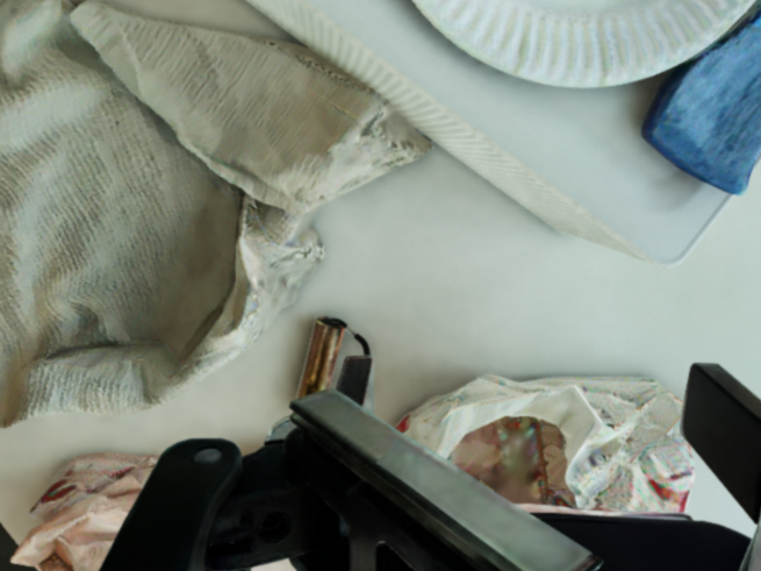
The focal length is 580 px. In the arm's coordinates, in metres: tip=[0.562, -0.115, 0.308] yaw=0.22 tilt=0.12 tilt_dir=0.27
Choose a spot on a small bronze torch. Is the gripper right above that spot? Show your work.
Small bronze torch: pixel (317, 359)
Going straight down, the gripper lands at: (411, 203)
Error right in the image ~ -0.074 m
Error up in the image ~ -0.125 m
Image right, in the arm's axes = (cos(yaw), sin(yaw)) = (cos(0.22), sin(0.22)) = (0.976, 0.218)
Image up, in the arm's axes = (-sin(yaw), cos(yaw)) = (-0.218, 0.976)
Move = error right * image right + error up * image up = -0.074 * (0.976, 0.218) + (-0.125) * (-0.218, 0.976) = (-0.045, -0.138) m
New position = tip + move = (0.562, -0.115) + (-0.045, -0.138) = (0.517, -0.253) m
Distance to move = sqrt((-0.045)**2 + (-0.138)**2) = 0.145 m
Lined up (within 0.02 m)? 0.145 >= 0.02, so no
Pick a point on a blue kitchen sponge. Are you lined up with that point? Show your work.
Blue kitchen sponge: pixel (713, 114)
Going straight down, the gripper lands at: (411, 203)
Error right in the image ~ 0.141 m
Error up in the image ~ 0.078 m
Image right, in the arm's axes = (cos(yaw), sin(yaw)) = (cos(0.22), sin(0.22)) = (0.976, 0.218)
Image up, in the arm's axes = (-sin(yaw), cos(yaw)) = (-0.218, 0.976)
Move = error right * image right + error up * image up = 0.141 * (0.976, 0.218) + 0.078 * (-0.218, 0.976) = (0.121, 0.107) m
New position = tip + move = (0.562, -0.115) + (0.121, 0.107) = (0.683, -0.008) m
Distance to move = sqrt(0.121**2 + 0.107**2) = 0.162 m
Lined up (within 0.02 m)? 0.162 >= 0.02, so no
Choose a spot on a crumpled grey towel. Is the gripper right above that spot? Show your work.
Crumpled grey towel: pixel (60, 216)
Going straight down, the gripper lands at: (411, 203)
Error right in the image ~ -0.260 m
Error up in the image ~ -0.015 m
Image right, in the arm's axes = (cos(yaw), sin(yaw)) = (cos(0.22), sin(0.22)) = (0.976, 0.218)
Image up, in the arm's axes = (-sin(yaw), cos(yaw)) = (-0.218, 0.976)
Move = error right * image right + error up * image up = -0.260 * (0.976, 0.218) + (-0.015) * (-0.218, 0.976) = (-0.250, -0.071) m
New position = tip + move = (0.562, -0.115) + (-0.250, -0.071) = (0.312, -0.186) m
Distance to move = sqrt((-0.250)**2 + (-0.071)**2) = 0.260 m
Lined up (within 0.02 m)? 0.260 >= 0.02, so no
